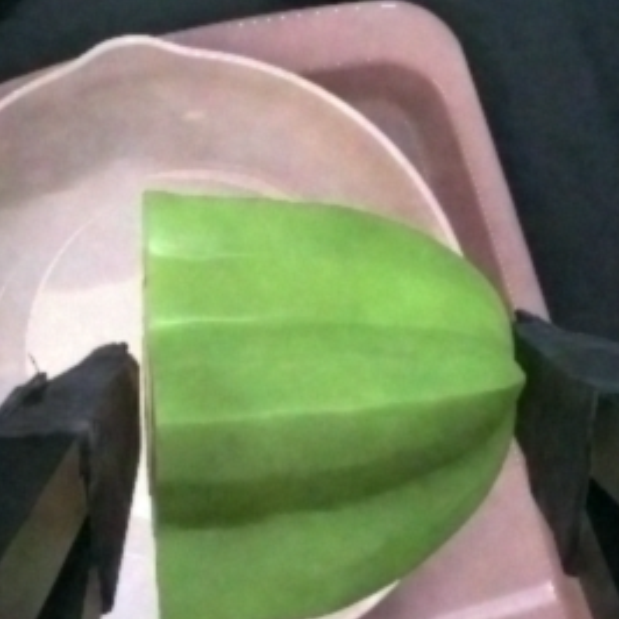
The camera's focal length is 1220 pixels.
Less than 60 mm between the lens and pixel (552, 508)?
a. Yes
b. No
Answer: b
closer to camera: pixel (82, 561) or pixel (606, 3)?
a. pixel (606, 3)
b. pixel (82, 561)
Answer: b
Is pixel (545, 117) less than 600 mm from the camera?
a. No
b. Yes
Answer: b
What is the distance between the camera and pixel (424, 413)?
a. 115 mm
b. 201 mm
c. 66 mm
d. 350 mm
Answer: a
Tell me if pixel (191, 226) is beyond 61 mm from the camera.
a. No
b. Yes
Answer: b
